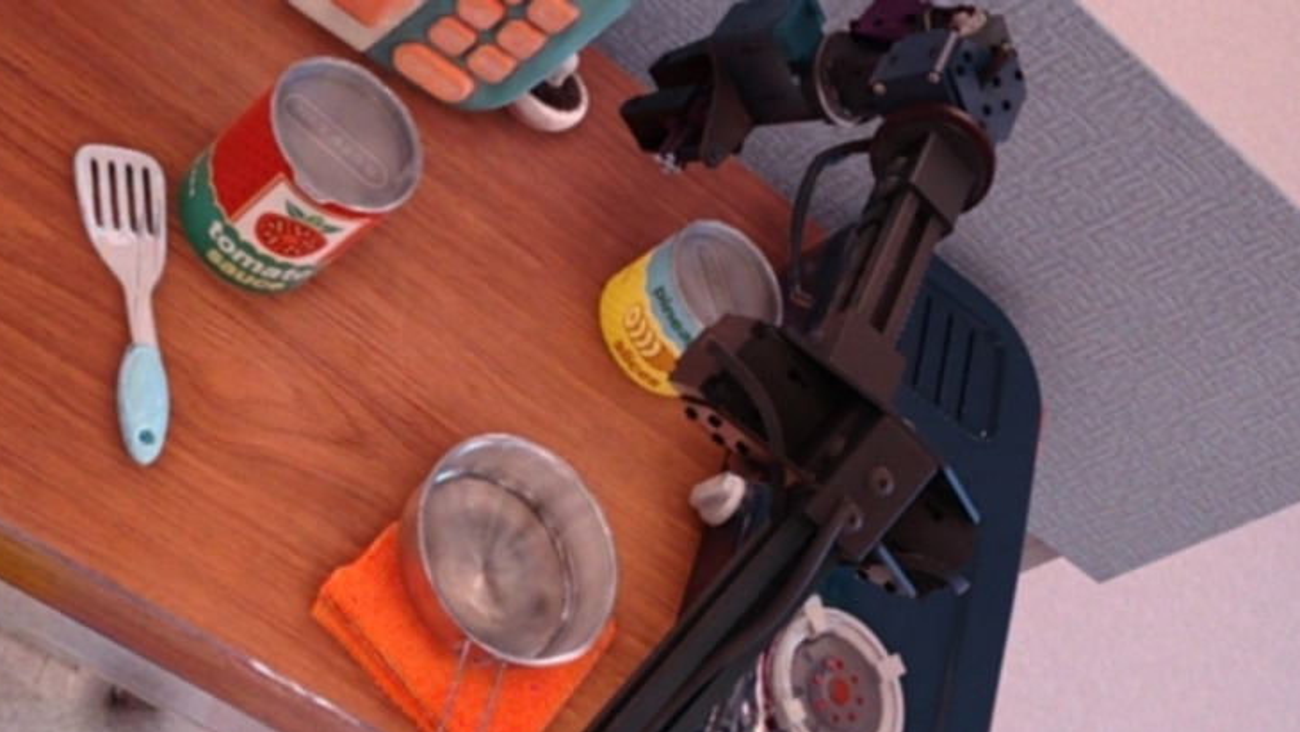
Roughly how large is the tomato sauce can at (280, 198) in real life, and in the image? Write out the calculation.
Actual span ≈ 10.2 cm
Edges: (211, 268), (391, 89)
Span in the image = sqrt((391 - 211)^2 + (268 - 89)^2) = 254 px
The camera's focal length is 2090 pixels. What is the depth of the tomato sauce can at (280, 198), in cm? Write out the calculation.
Depth = focal length * actual span / span in the image = 2090 * 10.2 / 254 = 83.9 cm
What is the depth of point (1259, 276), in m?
1.087
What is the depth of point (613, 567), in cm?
88.5
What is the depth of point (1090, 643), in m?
2.324
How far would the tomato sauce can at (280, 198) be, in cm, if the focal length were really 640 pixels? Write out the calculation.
Depth = focal length * actual span / span in the image = 640 * 10.2 / 254 = 25.7 cm
